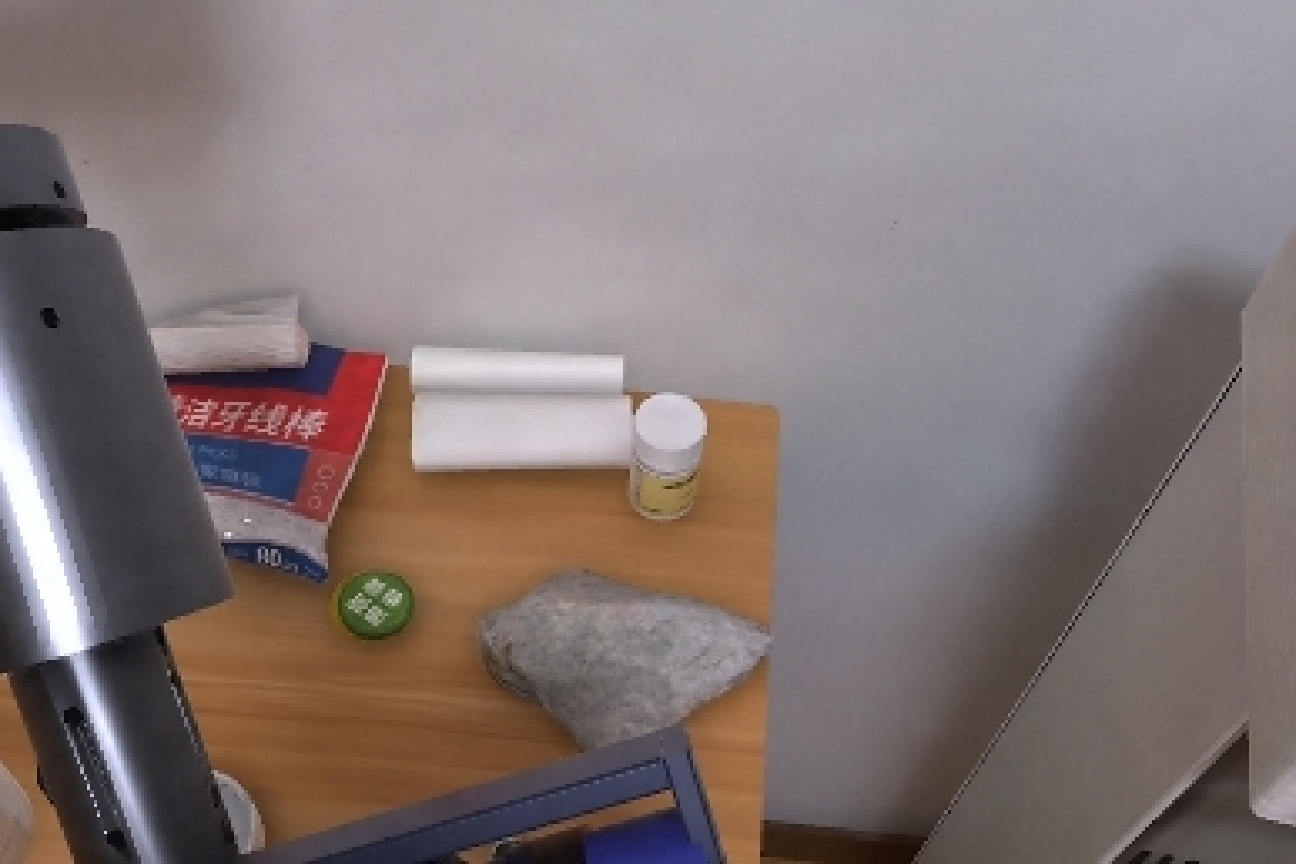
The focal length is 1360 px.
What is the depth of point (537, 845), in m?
0.34
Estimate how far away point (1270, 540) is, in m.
0.48
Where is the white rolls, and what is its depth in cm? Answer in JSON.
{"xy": [490, 443], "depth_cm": 75.2}
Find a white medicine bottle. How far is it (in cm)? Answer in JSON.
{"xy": [671, 493], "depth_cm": 74.2}
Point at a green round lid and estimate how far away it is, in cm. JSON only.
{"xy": [370, 597], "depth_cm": 71.7}
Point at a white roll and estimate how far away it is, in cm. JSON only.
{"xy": [570, 376], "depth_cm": 76.9}
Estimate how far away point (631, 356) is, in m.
0.80
